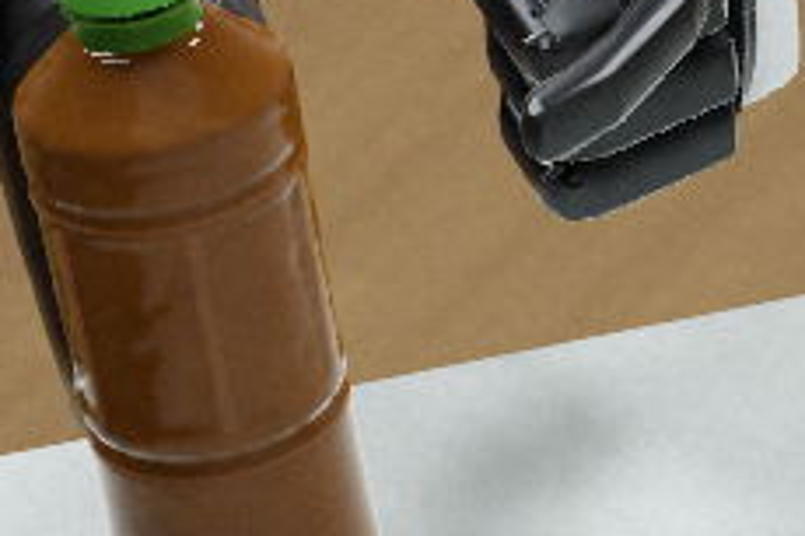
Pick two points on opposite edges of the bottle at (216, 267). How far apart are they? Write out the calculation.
Real size ≈ 5.9 cm
Opposite edges: (56, 300), (321, 247)
Size in the image = √((321 − 56)² + (300 − 247)²) = 270 px
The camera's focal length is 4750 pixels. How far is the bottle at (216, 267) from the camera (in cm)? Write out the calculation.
Distance from the camera = focal length × real size ÷ size in the image = 4750 × 5.9 ÷ 270 = 103.8 cm
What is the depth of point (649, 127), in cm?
112.6
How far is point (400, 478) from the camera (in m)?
1.186
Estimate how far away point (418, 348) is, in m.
2.644
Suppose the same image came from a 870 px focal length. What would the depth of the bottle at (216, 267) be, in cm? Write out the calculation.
Distance from the camera = focal length × real size ÷ size in the image = 870 × 5.9 ÷ 270 = 19.0 cm
